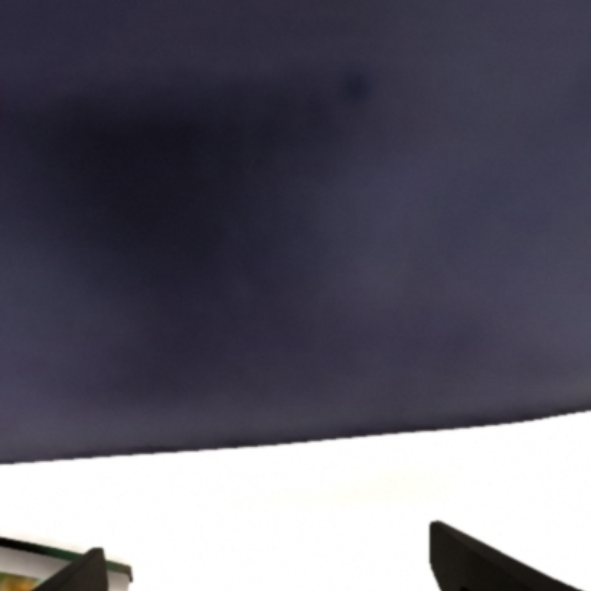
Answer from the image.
<question>right of the claw: the point at (336, 574)? Format: JSON</question>
<answer>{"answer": true}</answer>
<question>Distance the end effector must still advance to draw level with the point at (336, 574)? Use millimetres. Format: JSON</question>
<answer>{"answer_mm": 45}</answer>
